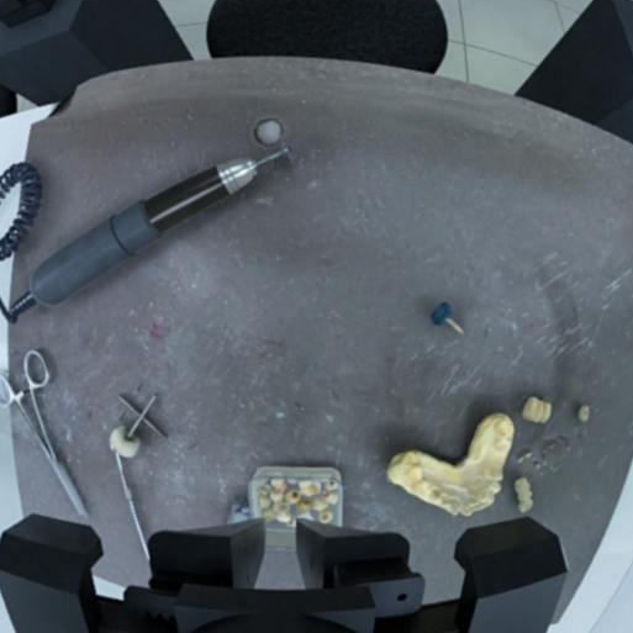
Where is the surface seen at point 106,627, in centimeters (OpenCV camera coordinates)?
(-6.0, 9.2, 7.1)

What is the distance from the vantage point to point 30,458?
209 millimetres

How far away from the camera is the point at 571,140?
18.9cm

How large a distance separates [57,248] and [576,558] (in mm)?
437

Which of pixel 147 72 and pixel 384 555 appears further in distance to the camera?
pixel 147 72

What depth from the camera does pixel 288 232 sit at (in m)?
0.199

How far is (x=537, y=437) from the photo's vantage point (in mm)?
196

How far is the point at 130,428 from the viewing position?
0.204 metres

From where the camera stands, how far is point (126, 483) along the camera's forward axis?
20.1 cm

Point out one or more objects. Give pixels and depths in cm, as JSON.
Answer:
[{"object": "dark coiled handpiece cord", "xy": [11, 180], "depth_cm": 19.4}, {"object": "steel hemostat forceps", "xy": [61, 470], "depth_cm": 20.2}, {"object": "yellow dental model", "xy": [465, 496], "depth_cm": 17.5}, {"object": "gray rotary handpiece", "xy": [58, 268], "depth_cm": 17.4}]

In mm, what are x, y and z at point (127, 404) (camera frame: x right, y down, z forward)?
(-112, 52, 199)

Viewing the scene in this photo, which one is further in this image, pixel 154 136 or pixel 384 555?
pixel 154 136

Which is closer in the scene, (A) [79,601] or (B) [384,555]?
(A) [79,601]

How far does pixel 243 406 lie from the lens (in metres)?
0.201

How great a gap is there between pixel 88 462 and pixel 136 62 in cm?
40.5

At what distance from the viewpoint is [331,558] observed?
103 millimetres

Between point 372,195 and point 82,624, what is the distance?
223 millimetres

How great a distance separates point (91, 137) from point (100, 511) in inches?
10.25
